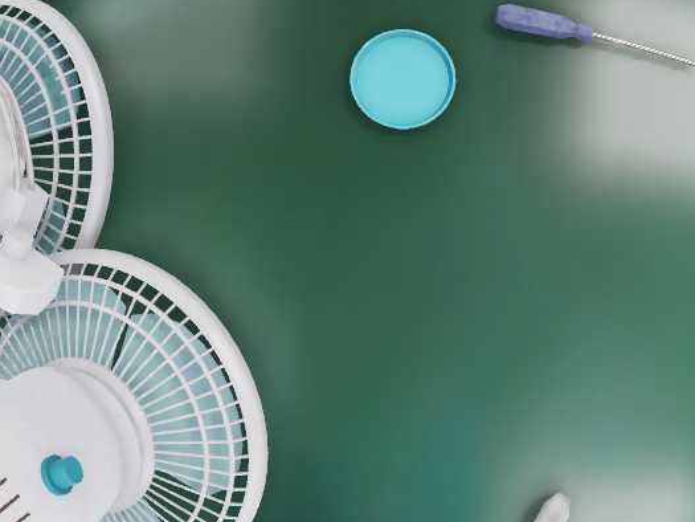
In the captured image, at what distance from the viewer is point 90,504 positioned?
0.698 feet

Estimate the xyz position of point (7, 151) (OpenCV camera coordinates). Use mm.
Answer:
(-188, -60, 235)

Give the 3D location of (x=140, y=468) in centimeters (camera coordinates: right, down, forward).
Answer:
(-11.8, 11.4, 25.5)

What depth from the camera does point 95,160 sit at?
277 millimetres

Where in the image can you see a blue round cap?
[424,80]

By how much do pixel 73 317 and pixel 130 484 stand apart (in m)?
0.108

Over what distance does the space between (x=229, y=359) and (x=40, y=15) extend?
0.242 m

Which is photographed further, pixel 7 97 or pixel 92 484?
pixel 7 97

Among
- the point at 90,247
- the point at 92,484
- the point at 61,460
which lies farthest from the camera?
the point at 90,247

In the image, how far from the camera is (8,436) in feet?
0.611

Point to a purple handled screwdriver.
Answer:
[531, 21]

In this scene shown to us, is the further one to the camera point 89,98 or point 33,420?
point 89,98

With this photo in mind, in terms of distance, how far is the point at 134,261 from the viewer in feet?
0.906

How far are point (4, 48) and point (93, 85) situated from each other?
0.088 m

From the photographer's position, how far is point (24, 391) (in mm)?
221

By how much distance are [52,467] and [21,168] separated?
158 millimetres

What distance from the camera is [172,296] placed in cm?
27.2

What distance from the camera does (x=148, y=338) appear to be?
10.41 inches

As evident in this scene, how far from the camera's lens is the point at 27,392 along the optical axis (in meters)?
0.221
